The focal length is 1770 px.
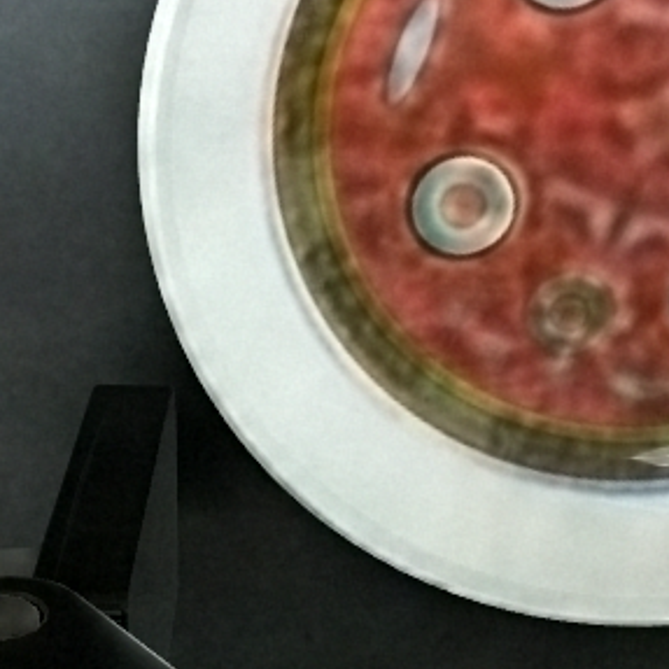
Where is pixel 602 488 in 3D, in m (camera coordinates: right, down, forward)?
(0.025, 0.014, 0.164)

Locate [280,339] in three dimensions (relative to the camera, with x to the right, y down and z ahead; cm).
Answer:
(-0.5, 0.0, 15.5)

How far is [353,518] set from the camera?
0.156 m

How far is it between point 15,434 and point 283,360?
0.031 m

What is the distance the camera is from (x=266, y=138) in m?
0.151

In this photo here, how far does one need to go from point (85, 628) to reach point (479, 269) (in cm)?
5.9

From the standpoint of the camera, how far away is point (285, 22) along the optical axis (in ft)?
0.482

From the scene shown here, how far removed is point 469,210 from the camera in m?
0.156

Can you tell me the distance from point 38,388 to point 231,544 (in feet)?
0.081

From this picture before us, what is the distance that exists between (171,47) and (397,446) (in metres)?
0.043

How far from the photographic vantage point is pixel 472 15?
0.149 m

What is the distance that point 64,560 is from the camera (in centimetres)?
12.7

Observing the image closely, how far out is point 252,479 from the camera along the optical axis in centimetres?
17.2

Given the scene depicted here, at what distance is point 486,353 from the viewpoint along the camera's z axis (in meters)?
0.161

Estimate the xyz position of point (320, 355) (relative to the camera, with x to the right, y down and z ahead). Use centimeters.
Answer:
(-0.1, 0.2, 15.7)

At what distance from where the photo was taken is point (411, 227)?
0.513 ft
